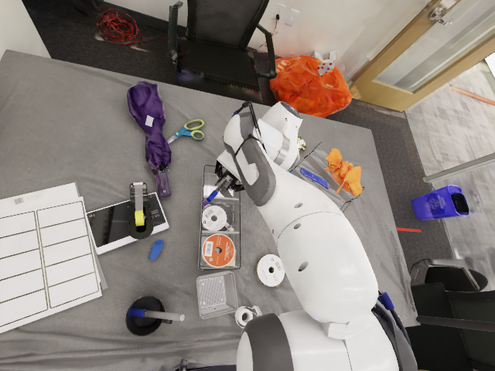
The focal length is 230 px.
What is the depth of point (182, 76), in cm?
123.9
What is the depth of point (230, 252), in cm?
68.8
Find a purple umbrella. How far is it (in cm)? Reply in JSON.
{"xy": [141, 101], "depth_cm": 73.4}
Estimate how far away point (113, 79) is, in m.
0.81
